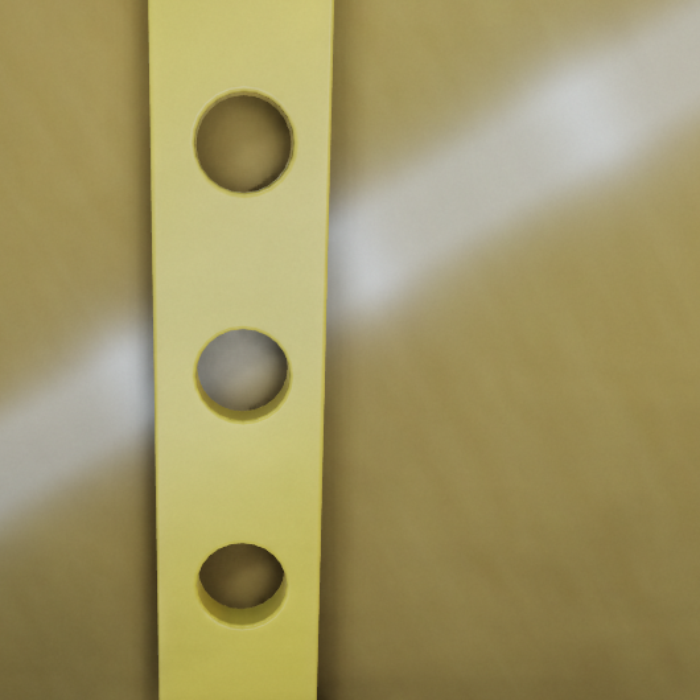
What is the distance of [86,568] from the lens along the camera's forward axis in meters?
0.109

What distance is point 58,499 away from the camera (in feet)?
0.347

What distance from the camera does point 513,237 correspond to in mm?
107

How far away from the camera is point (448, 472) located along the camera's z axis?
0.372 feet

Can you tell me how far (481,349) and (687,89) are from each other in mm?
42

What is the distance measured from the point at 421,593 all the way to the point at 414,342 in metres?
0.038

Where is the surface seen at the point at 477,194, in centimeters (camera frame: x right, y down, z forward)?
(1.6, -2.1, 10.5)

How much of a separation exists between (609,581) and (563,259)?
48 millimetres

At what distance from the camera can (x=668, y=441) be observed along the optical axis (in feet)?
0.384

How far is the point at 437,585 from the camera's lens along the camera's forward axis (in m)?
0.117

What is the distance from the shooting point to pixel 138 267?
10.0cm

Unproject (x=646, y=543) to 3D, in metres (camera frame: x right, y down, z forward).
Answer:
(0.042, 0.028, 0.120)

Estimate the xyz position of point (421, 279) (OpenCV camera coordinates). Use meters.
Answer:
(0.009, -0.010, 0.107)

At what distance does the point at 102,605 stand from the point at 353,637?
37 millimetres

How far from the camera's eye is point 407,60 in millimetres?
100

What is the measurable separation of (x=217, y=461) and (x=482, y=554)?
42 mm

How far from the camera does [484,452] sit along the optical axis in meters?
0.113
